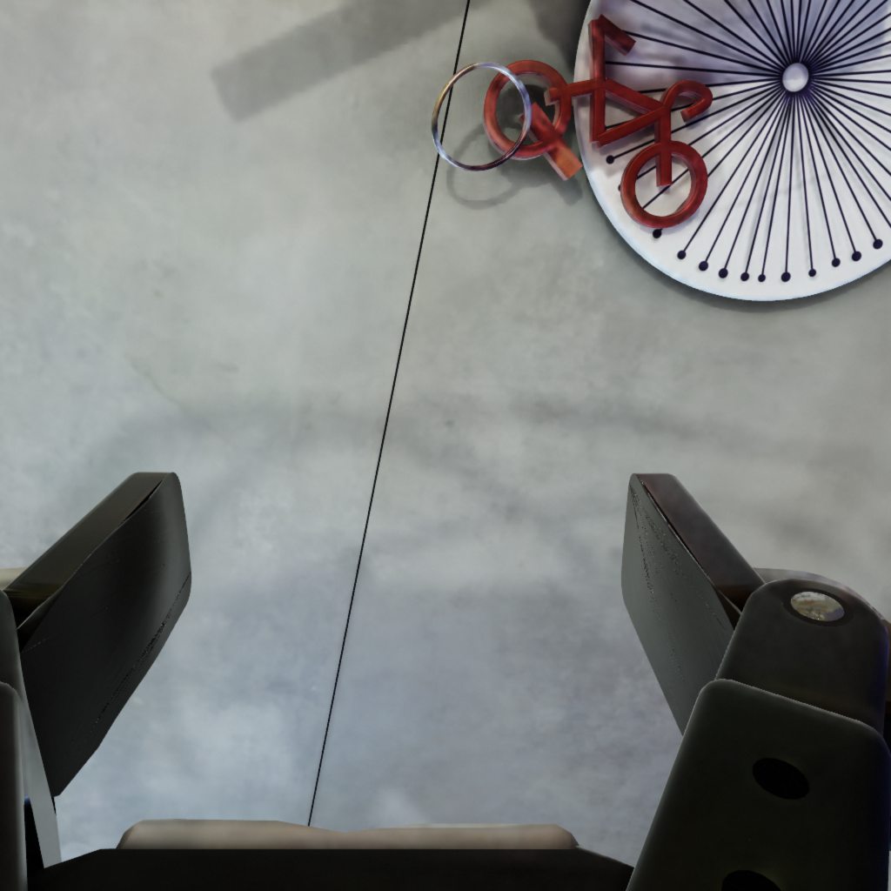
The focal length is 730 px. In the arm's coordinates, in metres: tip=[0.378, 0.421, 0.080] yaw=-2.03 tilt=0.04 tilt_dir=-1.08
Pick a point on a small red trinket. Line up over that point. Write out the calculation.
Small red trinket: at (544, 127)
Going straight down, the gripper lands at: (417, 394)
Error right in the image ≈ 0.031 m
Error up in the image ≈ 0.066 m
Image right, in the arm's axes = (cos(yaw), sin(yaw)) = (cos(-2.03), sin(-2.03)) = (-0.443, -0.896)
Image up, in the arm's axes = (-sin(yaw), cos(yaw)) = (0.896, -0.443)
Move = error right × image right + error up × image up = 0.031 × (-0.443, -0.896) + 0.066 × (0.896, -0.443) = (0.045, -0.057) m
New position = tip + move = (0.378, 0.421) + (0.045, -0.057) = (0.423, 0.364) m
Distance to move = √(0.045² + (-0.057)²) = 0.073 m
Lined up to begin with (within 0.02 m)? 0.073 ≥ 0.02, so no
